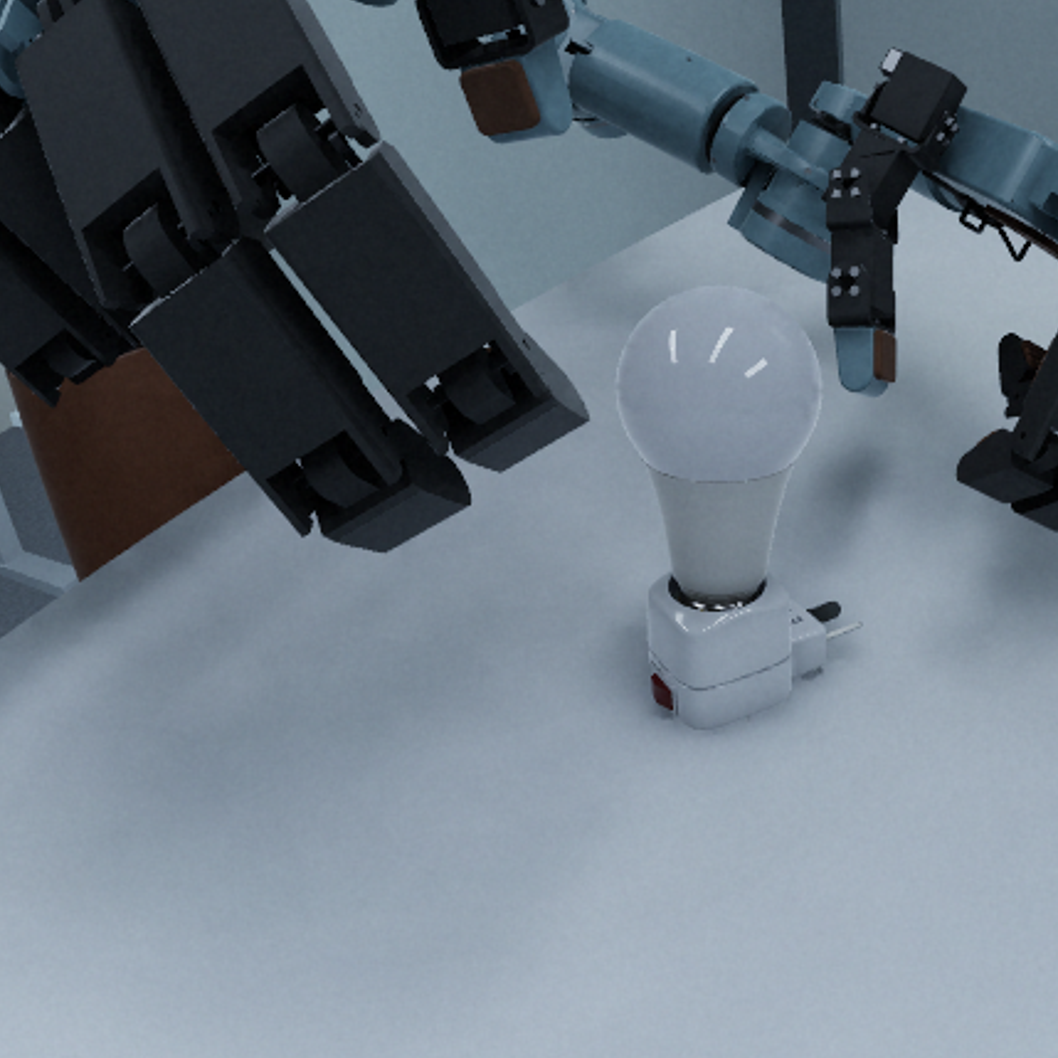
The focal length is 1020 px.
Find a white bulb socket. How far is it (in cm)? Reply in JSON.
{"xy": [755, 672], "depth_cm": 32.8}
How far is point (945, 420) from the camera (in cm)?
52.5
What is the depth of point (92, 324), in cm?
18.4
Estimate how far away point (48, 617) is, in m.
0.442
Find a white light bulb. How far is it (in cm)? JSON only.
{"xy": [696, 432], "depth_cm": 27.4}
